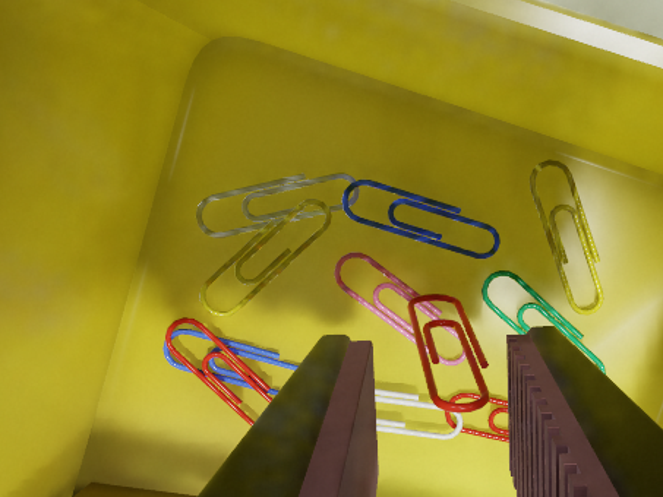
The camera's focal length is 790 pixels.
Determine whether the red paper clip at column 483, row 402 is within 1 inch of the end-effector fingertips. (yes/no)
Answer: yes
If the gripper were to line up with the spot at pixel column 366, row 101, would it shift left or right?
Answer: That's left.
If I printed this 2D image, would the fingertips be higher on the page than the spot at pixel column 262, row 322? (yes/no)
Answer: No.
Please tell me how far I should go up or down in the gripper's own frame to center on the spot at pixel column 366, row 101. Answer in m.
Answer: Shift 0.043 meters up.
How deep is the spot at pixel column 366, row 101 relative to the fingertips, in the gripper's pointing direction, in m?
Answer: Close to 0.061 meters.
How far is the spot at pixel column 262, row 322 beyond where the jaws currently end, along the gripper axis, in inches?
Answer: Looks like 2.4 inches.
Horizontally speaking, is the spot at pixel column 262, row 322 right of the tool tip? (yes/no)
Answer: no
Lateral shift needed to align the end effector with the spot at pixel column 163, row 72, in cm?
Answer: It's 5.0 centimeters to the left.
